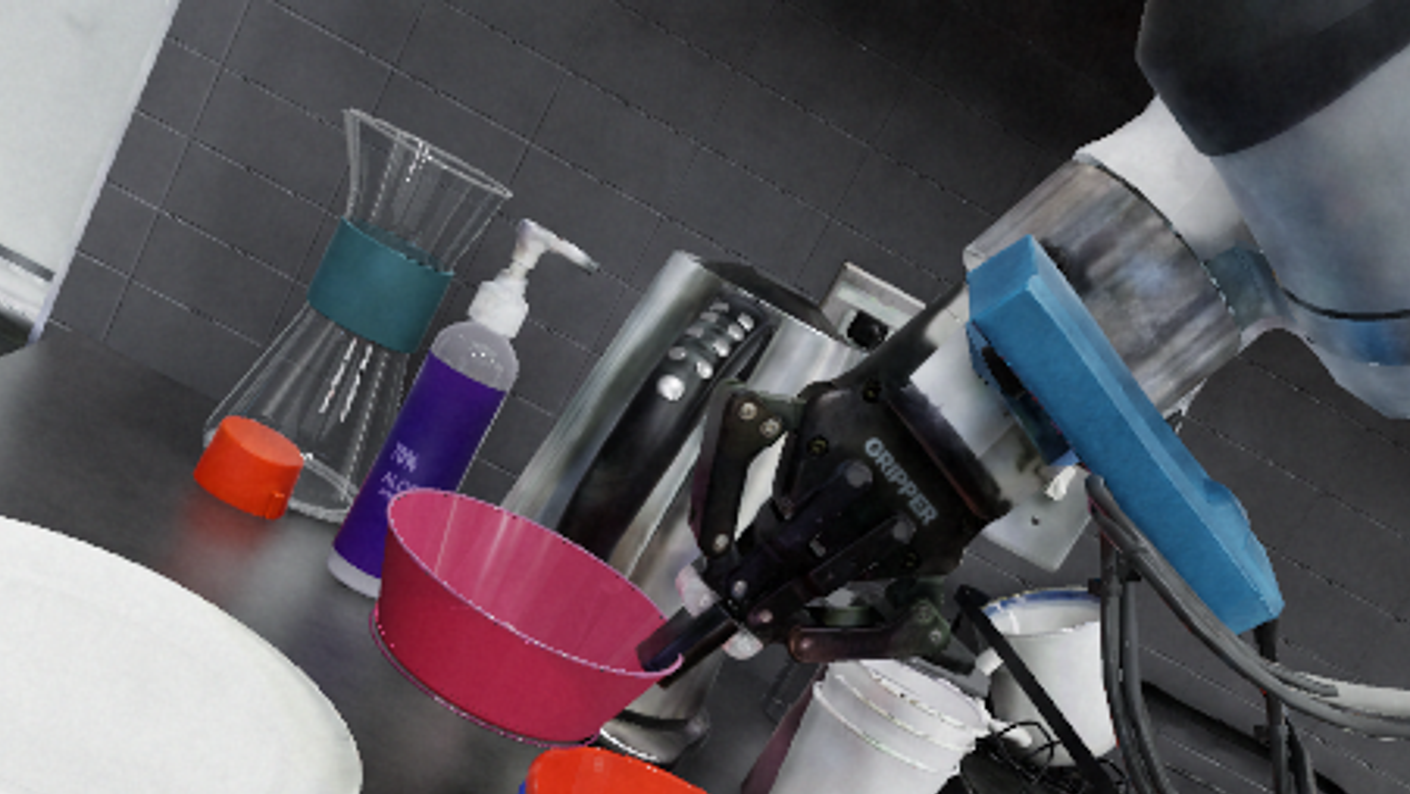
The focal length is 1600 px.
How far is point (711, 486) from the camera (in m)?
0.549
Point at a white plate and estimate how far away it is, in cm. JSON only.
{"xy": [154, 711], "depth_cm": 60.9}
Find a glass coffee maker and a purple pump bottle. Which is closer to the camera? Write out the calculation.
Glass coffee maker: at (354, 404), depth ≈ 91.4 cm
Purple pump bottle: at (445, 451), depth ≈ 82.5 cm
Compare the depths: 82.5 < 91.4
Answer: purple pump bottle
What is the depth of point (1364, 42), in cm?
37.8
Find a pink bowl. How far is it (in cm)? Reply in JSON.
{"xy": [539, 611], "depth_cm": 62.7}
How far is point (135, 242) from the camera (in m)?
1.014
